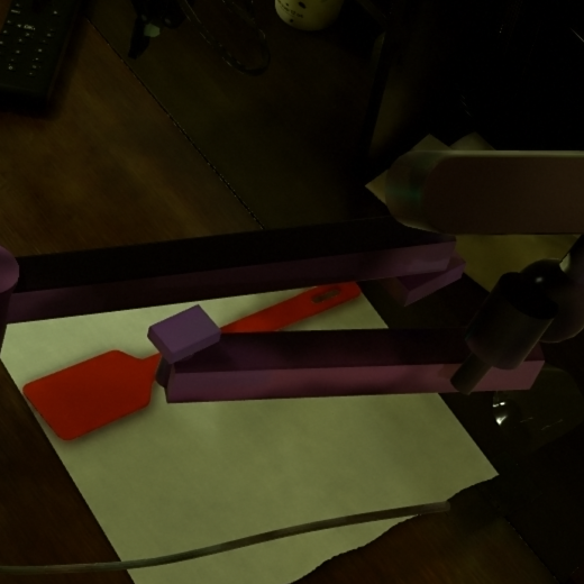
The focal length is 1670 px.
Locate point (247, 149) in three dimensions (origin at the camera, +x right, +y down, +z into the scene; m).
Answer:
(-0.036, -0.115, 1.350)

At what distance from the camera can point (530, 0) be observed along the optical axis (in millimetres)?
1311

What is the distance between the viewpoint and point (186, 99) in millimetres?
1374

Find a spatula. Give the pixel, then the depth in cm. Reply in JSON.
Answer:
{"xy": [62, 397], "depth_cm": 117.3}

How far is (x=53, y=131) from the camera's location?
1334 millimetres

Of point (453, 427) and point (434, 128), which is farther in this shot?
point (434, 128)

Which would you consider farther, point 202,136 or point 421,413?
point 202,136

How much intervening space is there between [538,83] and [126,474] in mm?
488

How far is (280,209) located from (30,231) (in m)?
0.196

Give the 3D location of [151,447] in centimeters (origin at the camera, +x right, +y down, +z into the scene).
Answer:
(-9.9, 10.9, 116.6)

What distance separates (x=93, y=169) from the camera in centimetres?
131.6

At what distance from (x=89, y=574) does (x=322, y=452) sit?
190 mm

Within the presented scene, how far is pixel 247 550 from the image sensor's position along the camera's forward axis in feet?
3.698

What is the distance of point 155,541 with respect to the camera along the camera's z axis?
3.682 ft

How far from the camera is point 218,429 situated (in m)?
1.182

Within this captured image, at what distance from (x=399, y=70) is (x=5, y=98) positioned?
31.8 cm

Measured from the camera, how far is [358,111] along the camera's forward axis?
4.569ft

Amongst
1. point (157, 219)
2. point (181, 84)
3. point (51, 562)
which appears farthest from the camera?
point (181, 84)
